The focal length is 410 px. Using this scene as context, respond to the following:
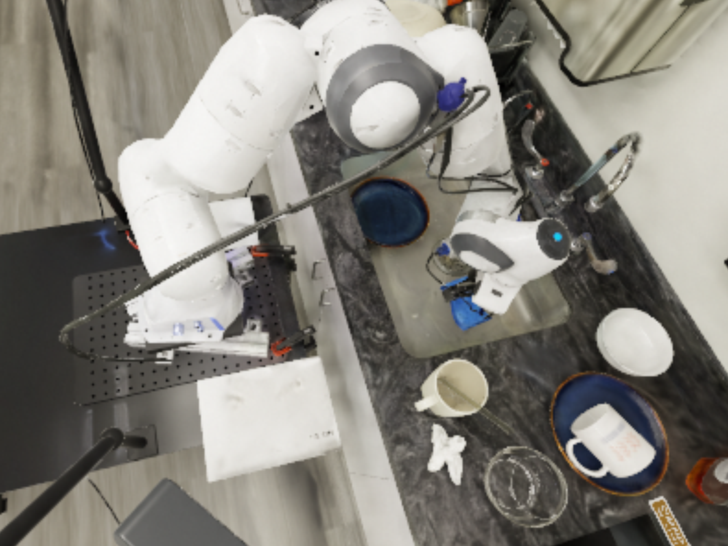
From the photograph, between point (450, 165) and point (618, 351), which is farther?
point (618, 351)

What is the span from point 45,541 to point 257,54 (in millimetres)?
1716

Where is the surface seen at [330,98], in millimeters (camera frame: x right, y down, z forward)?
(-37, -169, 404)

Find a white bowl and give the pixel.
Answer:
(649,355)

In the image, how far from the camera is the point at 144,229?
0.50 metres

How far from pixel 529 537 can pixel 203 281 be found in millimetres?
704

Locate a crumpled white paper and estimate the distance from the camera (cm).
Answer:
(443, 452), 74.1 cm

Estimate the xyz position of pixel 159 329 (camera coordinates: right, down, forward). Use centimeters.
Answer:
(-42.4, 11.6, 78.5)

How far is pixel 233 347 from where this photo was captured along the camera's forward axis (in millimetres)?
843

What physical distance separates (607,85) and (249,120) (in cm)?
82.5

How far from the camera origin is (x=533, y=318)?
106.6 centimetres

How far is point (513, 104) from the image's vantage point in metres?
1.18

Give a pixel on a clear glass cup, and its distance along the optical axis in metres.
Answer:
(537,495), 0.760 metres

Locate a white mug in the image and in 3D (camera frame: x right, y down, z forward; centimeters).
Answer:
(616, 451), at (42.1, 30.6, 75.3)

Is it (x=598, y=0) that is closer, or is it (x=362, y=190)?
(x=598, y=0)

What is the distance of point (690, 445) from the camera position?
863 mm

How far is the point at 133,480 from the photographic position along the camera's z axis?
1359mm

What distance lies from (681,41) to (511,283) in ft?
1.53

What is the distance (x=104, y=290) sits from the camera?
34.77 inches

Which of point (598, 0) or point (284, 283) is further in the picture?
point (284, 283)

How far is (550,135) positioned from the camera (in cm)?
108.2
